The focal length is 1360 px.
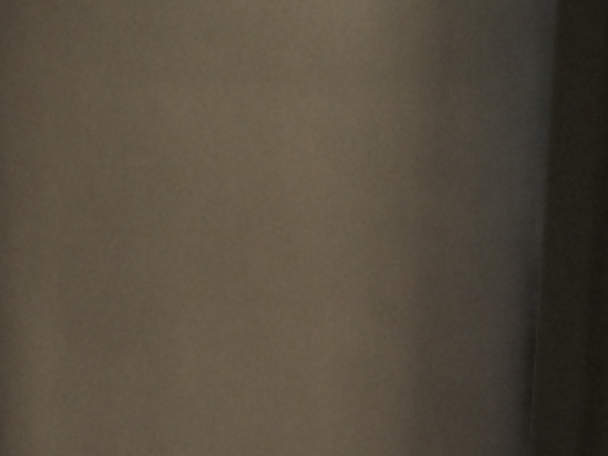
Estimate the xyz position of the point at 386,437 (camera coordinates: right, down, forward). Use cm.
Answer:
(0.6, 1.5, 9.7)

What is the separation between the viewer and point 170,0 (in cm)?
8.9

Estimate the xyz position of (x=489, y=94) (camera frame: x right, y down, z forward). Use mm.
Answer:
(13, -9, 94)

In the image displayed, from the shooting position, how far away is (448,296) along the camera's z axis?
9.6 cm

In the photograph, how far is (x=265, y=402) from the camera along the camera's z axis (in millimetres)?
95

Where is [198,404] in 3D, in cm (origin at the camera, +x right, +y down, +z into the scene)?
(-0.7, 1.2, 9.5)

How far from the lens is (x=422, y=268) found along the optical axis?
0.095 m

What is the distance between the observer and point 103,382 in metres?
0.095

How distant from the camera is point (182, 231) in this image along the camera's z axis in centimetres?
9.3

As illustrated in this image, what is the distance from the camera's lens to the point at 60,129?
9.2 centimetres

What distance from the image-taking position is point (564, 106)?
8.4 centimetres

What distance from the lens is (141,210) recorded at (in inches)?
3.63
